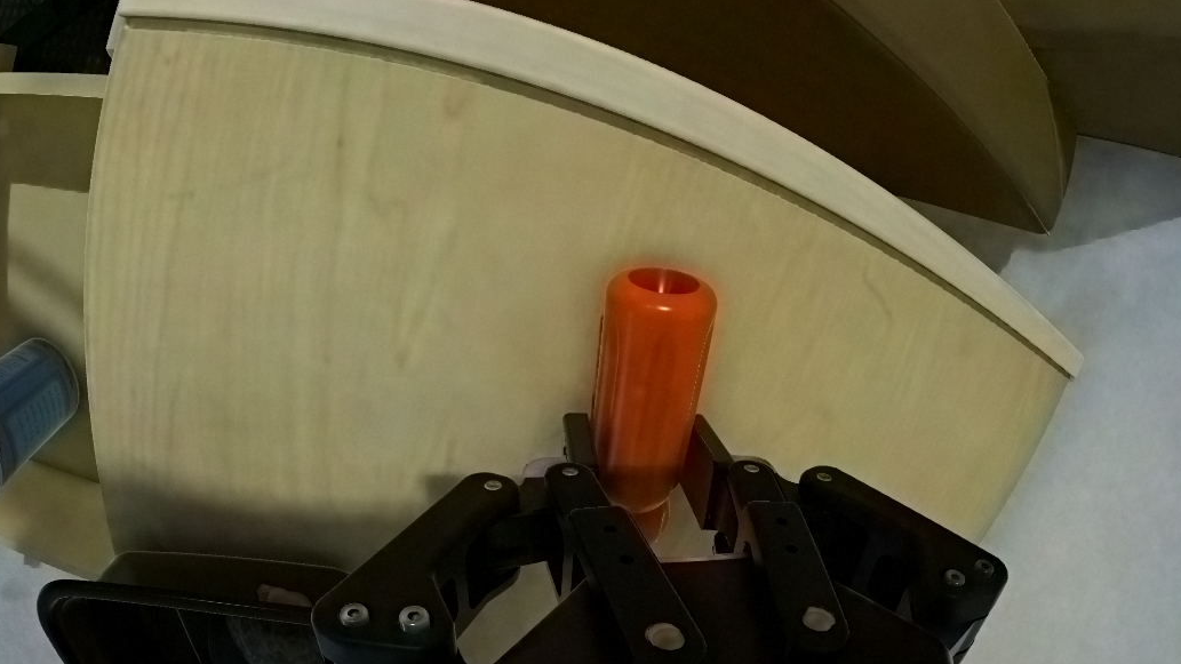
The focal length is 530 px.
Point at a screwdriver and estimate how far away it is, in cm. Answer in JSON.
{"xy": [651, 441], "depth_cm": 13.9}
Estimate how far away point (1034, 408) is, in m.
0.243
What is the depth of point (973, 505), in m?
0.263
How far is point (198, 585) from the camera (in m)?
0.142
